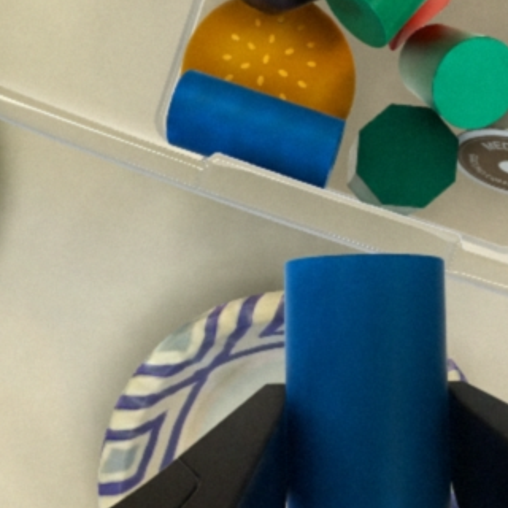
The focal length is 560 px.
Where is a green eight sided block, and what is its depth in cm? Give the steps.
Pixel: (408, 165)
Edge pixels: (368, 122), (434, 199)
Apparent size = √((434 - 368)² + (199 - 122)²) = 101 px
Physical size ≈ 3.8 cm
Distance = focal length · physical size / apparent size = 560 · 3.8 / 101 = 21.1 cm
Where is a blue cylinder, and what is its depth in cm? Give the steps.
Pixel: (378, 373)
Edge pixels: (287, 447), (448, 445)
Apparent size = √((448 - 287)² + (447 - 445)²) = 161 px
Physical size ≈ 2.7 cm
Distance = focal length · physical size / apparent size = 560 · 2.7 / 161 = 9.4 cm
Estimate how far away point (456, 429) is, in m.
0.095
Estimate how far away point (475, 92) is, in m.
0.186
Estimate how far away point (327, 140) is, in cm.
19.5
